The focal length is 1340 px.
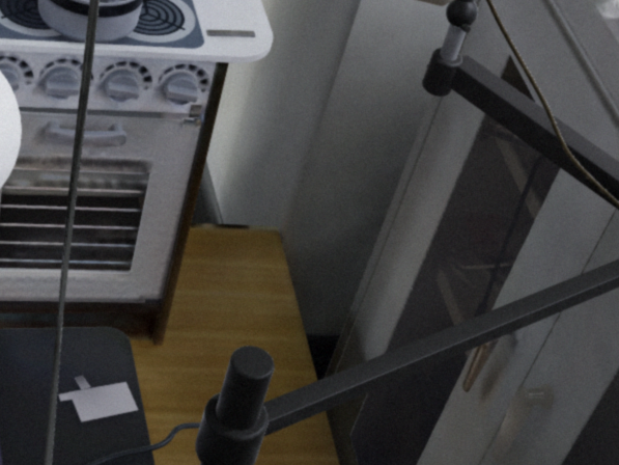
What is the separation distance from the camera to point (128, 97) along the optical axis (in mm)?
1585

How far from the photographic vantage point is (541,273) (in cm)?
155.2

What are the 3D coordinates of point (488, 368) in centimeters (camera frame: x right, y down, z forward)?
(22.1, 16.9, 167.2)

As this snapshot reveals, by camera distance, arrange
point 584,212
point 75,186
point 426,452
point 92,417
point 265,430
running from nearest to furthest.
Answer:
point 265,430 → point 75,186 → point 92,417 → point 584,212 → point 426,452

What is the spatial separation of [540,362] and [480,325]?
581mm

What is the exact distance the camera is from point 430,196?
1851 millimetres

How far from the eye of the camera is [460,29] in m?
1.18

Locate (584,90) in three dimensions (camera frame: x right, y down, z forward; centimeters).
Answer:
(29.7, -15.3, 147.2)

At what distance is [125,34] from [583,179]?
62.9cm

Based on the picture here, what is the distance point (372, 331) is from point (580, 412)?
612 mm

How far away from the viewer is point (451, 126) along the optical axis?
5.881ft

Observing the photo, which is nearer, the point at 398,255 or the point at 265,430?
the point at 265,430

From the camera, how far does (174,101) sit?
1.62m

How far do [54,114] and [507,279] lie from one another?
583mm

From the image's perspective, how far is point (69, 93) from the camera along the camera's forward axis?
1.56m

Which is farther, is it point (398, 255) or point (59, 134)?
point (398, 255)

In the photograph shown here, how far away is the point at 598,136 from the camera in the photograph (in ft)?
4.73
